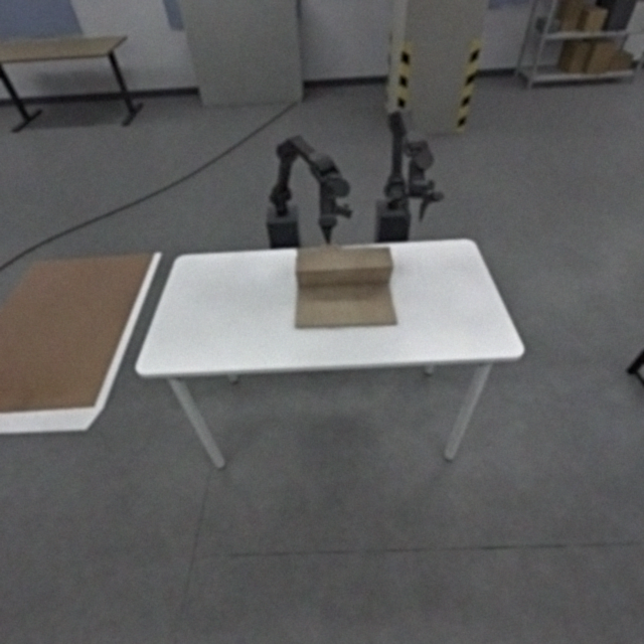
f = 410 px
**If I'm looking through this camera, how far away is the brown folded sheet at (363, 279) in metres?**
The camera is 1.43 metres from the brown folded sheet at (363, 279).

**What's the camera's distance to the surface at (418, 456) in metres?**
It's roughly 1.85 metres from the lens.

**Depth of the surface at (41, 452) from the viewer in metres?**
1.96 metres.

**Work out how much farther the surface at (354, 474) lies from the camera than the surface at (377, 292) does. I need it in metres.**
Approximately 0.38 metres.

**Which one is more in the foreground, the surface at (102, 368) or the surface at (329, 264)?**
Pretty sure it's the surface at (329, 264).

